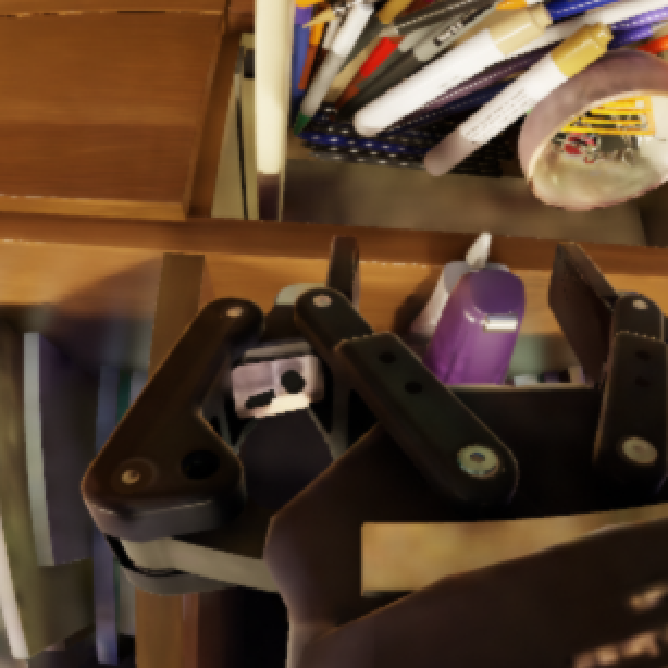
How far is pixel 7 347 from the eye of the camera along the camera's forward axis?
0.334 m

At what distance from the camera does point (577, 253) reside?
0.148 meters

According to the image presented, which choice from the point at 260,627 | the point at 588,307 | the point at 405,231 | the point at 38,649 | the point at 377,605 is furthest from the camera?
the point at 260,627

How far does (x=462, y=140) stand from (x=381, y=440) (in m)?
0.243

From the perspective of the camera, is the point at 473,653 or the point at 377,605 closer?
the point at 473,653

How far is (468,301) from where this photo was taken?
8.39 inches

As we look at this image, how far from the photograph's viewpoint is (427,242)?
0.242 m

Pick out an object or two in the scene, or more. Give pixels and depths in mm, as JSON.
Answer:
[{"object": "thin book", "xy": [42, 595], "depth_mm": 299}]

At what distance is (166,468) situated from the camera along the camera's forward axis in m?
0.079

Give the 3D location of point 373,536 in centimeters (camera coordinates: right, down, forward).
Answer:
(0.5, 2.7, 7.0)

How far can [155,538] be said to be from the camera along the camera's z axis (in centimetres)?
7.7

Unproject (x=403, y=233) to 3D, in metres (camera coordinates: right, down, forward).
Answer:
(0.031, -0.044, 0.242)

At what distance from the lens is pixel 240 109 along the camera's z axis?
0.958ft

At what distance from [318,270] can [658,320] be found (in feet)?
0.515

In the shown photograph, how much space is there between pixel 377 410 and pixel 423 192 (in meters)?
0.303

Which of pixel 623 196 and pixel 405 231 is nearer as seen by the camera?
pixel 405 231

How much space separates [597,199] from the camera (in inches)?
12.20

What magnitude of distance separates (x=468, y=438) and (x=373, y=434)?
0.018m
